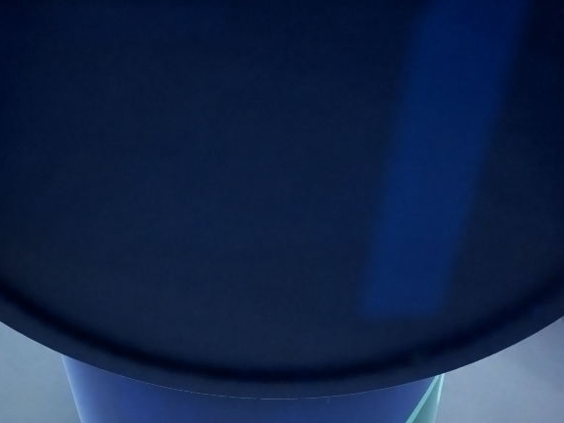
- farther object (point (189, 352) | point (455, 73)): point (189, 352)
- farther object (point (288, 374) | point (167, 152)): point (288, 374)
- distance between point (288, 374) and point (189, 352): 0.01 metres
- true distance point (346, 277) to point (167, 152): 0.02 metres
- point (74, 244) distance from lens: 0.08 metres
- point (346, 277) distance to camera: 0.08 metres
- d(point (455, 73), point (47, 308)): 0.05 metres
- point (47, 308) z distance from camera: 0.09 metres
